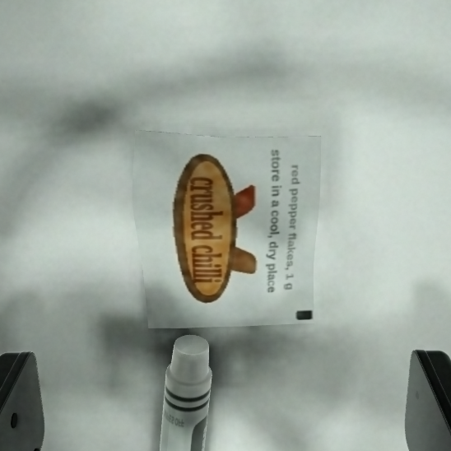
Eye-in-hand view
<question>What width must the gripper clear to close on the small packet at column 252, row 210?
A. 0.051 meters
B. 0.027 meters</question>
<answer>A</answer>
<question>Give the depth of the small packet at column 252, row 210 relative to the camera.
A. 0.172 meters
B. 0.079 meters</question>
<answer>A</answer>
